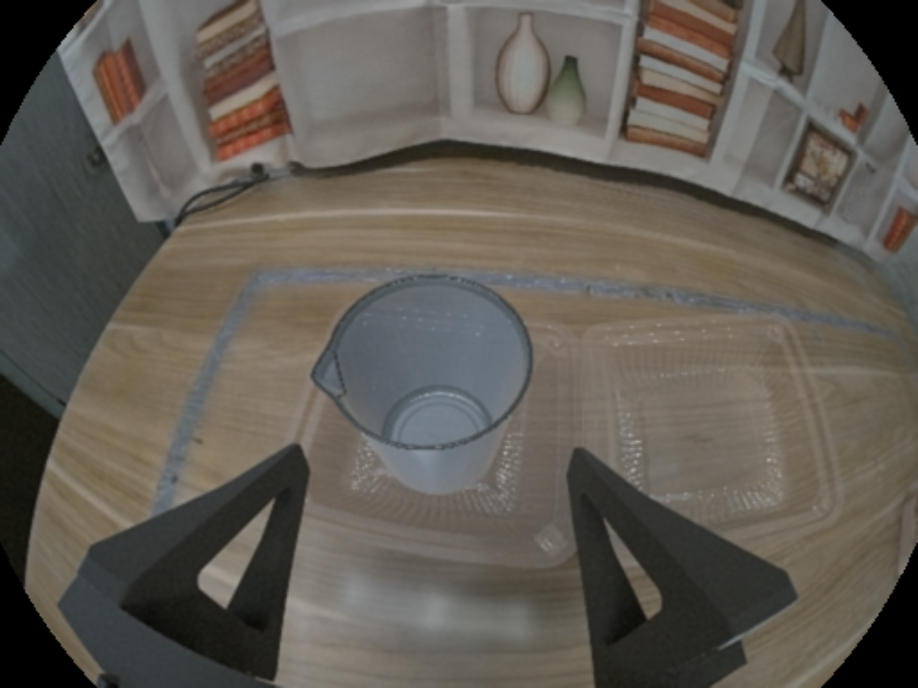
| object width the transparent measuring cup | 7.7 cm |
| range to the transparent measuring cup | 16.0 cm |
